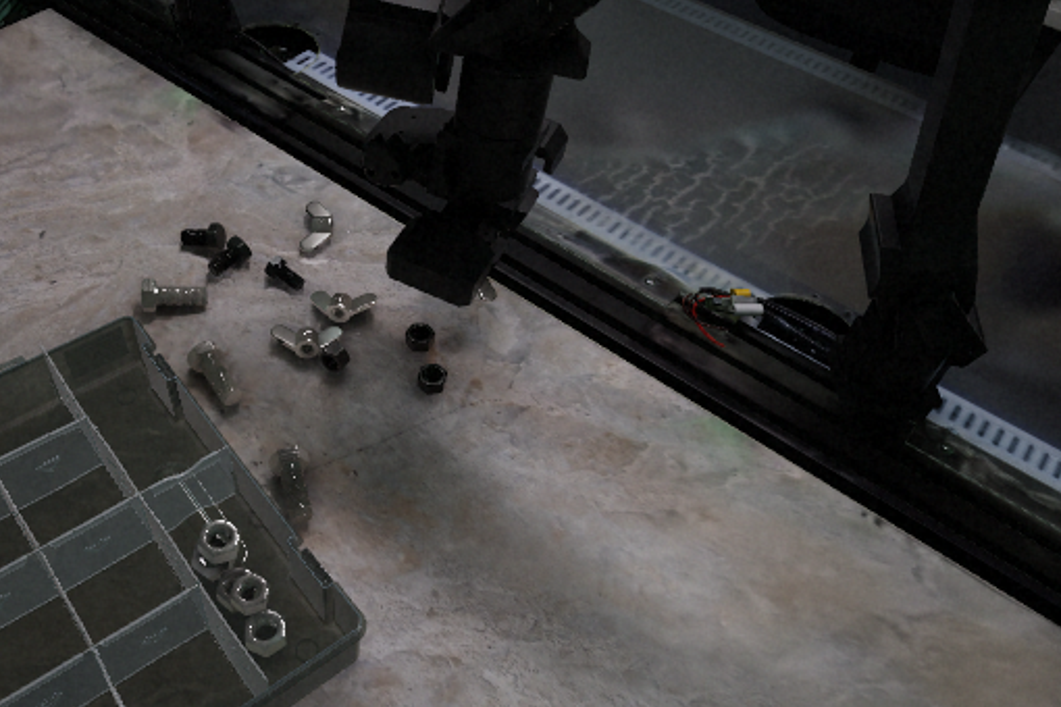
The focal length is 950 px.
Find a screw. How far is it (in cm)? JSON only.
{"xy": [288, 466], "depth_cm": 63.8}
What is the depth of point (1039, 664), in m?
0.594
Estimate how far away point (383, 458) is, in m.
0.669
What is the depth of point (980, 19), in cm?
48.7
